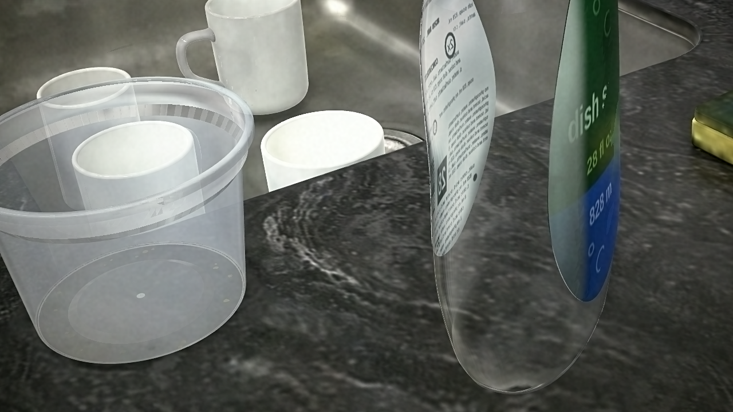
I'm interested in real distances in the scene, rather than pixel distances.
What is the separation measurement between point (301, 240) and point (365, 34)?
0.595 m

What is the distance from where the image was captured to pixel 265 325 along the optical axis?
473 mm

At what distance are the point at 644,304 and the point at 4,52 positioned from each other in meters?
0.715

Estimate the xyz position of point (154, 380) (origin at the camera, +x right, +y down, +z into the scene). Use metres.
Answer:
(-0.081, 0.067, 0.449)

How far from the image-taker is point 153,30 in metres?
1.067

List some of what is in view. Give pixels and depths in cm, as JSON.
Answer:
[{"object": "clear plastic tub", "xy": [89, 251], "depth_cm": 42.4}, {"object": "clear bottle", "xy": [489, 89], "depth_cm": 35.2}]

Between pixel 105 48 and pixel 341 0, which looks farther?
pixel 341 0

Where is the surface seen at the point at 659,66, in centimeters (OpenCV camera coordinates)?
(16.2, -7.8, 65.0)

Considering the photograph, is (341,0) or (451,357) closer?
(451,357)

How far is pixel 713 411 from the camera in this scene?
1.325 feet

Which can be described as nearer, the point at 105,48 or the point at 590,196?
the point at 590,196

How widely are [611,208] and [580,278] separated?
0.033m

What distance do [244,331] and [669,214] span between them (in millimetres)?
194

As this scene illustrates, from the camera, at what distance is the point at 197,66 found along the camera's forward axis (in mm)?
1080

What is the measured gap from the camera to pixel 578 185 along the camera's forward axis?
0.382 m

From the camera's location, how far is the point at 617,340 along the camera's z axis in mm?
443

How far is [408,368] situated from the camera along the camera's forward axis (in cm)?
44.1

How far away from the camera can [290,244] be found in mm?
525
